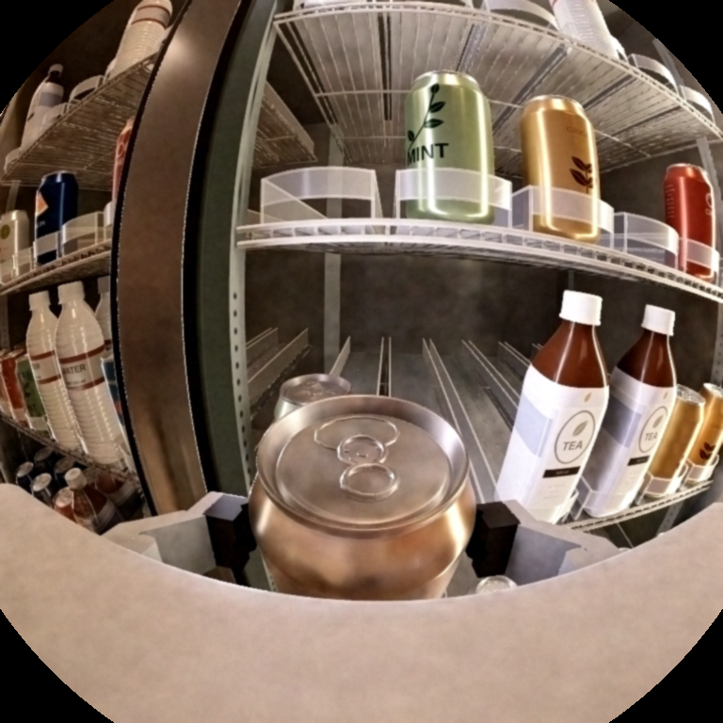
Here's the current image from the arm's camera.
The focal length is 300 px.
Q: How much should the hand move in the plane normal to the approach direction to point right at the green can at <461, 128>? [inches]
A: right: 2.5 inches, up: 7.8 inches
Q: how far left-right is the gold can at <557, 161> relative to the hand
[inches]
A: right: 5.4 inches
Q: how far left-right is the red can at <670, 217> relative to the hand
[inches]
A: right: 12.4 inches
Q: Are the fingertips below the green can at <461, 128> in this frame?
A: yes
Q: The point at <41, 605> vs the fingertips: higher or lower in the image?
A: lower
